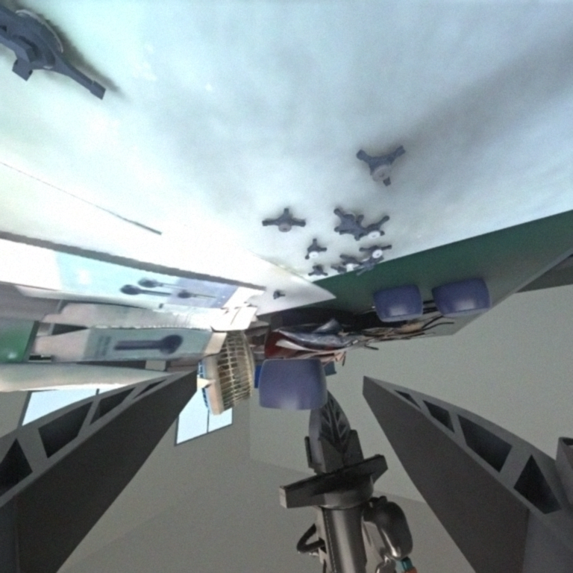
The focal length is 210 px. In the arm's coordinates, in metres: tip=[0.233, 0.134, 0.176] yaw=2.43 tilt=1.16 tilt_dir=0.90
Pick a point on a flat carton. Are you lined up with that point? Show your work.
Flat carton: at (28, 268)
Spot straight below the gripper: (270, 192)
Gap right in the picture ≈ -0.237 m
Gap up in the picture ≈ -0.066 m
Picture right, in the arm's axes = (cos(yaw), sin(yaw)) = (cos(2.43), sin(2.43)) = (-0.757, 0.653)
Picture up, in the arm's axes = (-sin(yaw), cos(yaw)) = (-0.653, -0.757)
Move = gap right × picture right + gap up × picture up = -0.237 × (-0.757, 0.653) + (-0.066) × (-0.653, -0.757) = (0.223, -0.105) m
Goal = tip + move = (0.233, 0.134) + (0.223, -0.105) = (0.456, 0.029) m
Distance to move = √(0.223² + (-0.105)²) = 0.246 m
Lined up (within 0.02 m)? 0.246 ≥ 0.02, so no
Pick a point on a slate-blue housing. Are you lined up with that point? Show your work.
Slate-blue housing: at (274, 392)
Spot straight below the gripper: (270, 192)
Gap right in the picture ≈ -0.009 m
Gap up in the picture ≈ -0.154 m
Picture right, in the arm's axes = (cos(yaw), sin(yaw)) = (cos(2.43), sin(2.43)) = (-0.757, 0.653)
Picture up, in the arm's axes = (-sin(yaw), cos(yaw)) = (-0.653, -0.757)
Move = gap right × picture right + gap up × picture up = -0.009 × (-0.757, 0.653) + (-0.154) × (-0.653, -0.757) = (0.107, 0.111) m
Goal = tip + move = (0.233, 0.134) + (0.107, 0.111) = (0.340, 0.245) m
Distance to move = √(0.107² + 0.111²) = 0.154 m
Lined up (within 0.02 m)? 0.154 ≥ 0.02, so no
